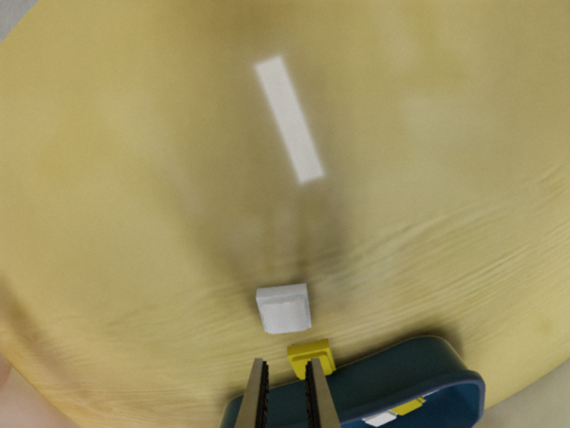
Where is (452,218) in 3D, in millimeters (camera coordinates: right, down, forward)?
(104, 3, 160)

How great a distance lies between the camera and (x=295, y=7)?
0.11 m

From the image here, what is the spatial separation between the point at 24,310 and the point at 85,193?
0.613 feet

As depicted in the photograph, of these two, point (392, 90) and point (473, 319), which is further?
point (473, 319)

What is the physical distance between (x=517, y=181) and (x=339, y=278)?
0.14 m

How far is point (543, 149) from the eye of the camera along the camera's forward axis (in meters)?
0.14

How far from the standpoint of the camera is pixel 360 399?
16.9cm

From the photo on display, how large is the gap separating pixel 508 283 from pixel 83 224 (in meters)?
0.32

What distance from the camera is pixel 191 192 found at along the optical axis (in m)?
0.15

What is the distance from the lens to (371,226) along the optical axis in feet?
0.53

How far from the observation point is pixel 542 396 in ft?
0.82

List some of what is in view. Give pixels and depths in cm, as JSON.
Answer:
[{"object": "white brick", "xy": [293, 304], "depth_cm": 16.6}]

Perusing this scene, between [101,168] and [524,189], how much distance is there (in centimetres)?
27.4

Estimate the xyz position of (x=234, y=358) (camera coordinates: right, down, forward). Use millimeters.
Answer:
(-41, 115, 209)

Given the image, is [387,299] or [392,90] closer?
[392,90]

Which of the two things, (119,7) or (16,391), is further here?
(16,391)

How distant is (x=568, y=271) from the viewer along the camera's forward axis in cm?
18.6

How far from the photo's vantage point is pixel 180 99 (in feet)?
0.43
